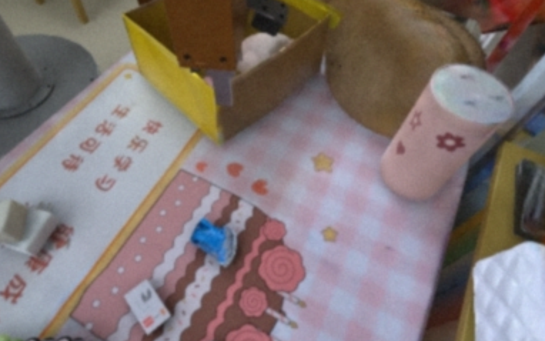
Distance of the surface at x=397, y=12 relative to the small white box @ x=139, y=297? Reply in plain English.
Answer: As the crow flies, the small white box @ x=139, y=297 to the surface at x=397, y=12 is 518 millimetres.
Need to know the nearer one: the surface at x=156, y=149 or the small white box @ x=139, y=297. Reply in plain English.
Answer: Of the surface at x=156, y=149 and the small white box @ x=139, y=297, the camera is closer to the small white box @ x=139, y=297.
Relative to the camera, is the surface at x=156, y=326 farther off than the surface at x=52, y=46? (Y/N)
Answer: N
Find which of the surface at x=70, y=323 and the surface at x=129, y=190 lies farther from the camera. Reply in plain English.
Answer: Of the surface at x=70, y=323 and the surface at x=129, y=190, the more remote from the camera is the surface at x=129, y=190.
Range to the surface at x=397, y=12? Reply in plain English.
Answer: The z-distance from the camera to the surface at x=397, y=12 is 521 millimetres.
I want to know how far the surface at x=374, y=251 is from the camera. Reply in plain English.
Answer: The camera is separated from the surface at x=374, y=251 by 445 millimetres.
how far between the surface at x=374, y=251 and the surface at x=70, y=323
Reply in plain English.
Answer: From the surface at x=374, y=251 to the surface at x=70, y=323 it is 356 millimetres.
